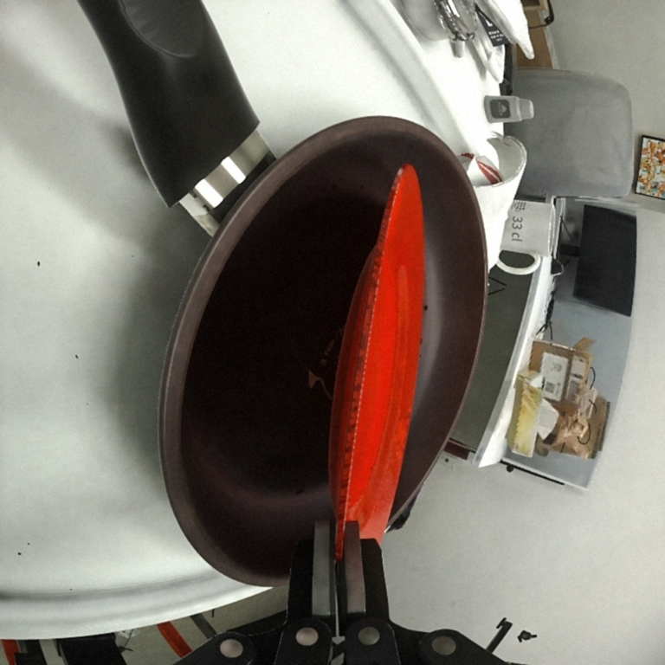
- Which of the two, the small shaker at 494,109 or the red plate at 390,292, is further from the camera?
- the small shaker
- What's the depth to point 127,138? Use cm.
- 9.8 centimetres
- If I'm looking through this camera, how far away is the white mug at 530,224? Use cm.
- 38.8 centimetres
